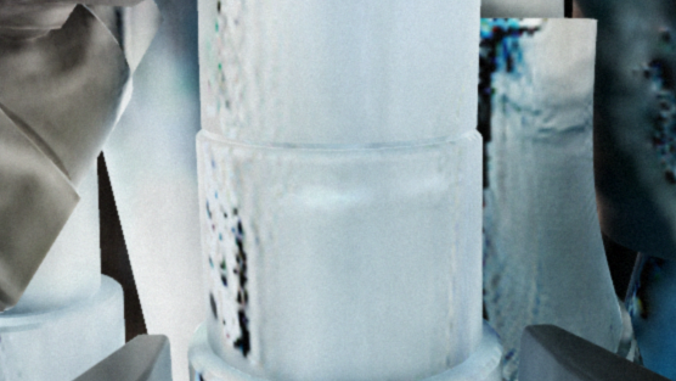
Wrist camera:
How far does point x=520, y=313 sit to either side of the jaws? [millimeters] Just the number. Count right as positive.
27
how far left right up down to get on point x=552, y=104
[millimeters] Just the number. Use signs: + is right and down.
29, -35
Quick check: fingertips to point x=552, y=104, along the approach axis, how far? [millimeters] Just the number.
9
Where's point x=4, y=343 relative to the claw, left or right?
left
